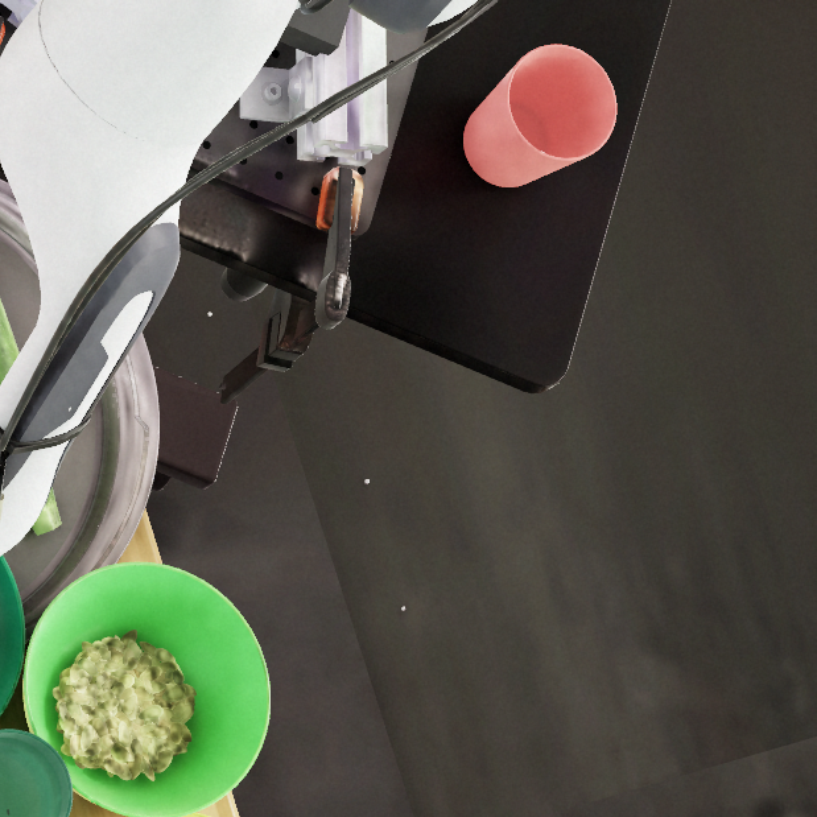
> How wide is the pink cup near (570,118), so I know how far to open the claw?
7 centimetres
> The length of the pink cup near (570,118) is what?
11 centimetres
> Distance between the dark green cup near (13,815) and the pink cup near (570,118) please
59 centimetres
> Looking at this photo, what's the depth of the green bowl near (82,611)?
333 centimetres
